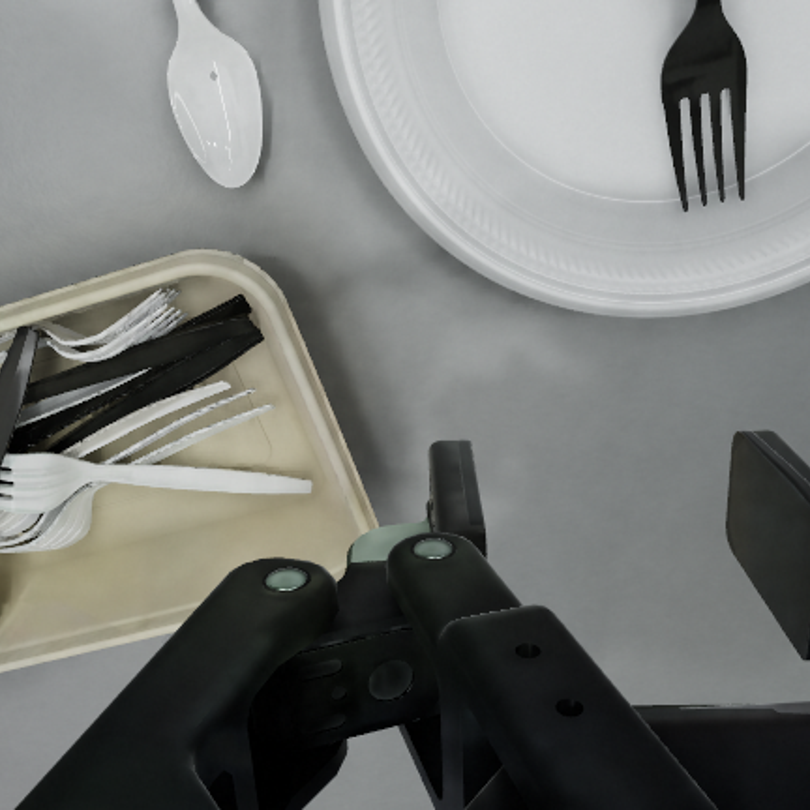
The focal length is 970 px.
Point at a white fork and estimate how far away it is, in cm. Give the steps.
Location: (36, 492)
Endpoints: (13, 482), (312, 482)
Size in the image = 312 - 13 = 299 px
True size ~ 11.8 cm
Distance from the camera = focal length * true size / size in the image = 970 * 11.8 / 299 = 38.3 cm
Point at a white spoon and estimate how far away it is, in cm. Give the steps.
Location: (216, 107)
Endpoints: (205, 17), (226, 187)
Size in the image = sqrt((226 - 205)**2 + (187 - 17)**2) = 171 px
True size ~ 5.5 cm
Distance from the camera = focal length * true size / size in the image = 970 * 5.5 / 171 = 31.2 cm
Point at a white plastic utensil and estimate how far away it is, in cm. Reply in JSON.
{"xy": [100, 441], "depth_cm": 38.7}
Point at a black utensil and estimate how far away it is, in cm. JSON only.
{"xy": [90, 372], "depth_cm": 36.5}
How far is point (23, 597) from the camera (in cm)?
42.2
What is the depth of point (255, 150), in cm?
33.1
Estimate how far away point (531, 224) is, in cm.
33.6
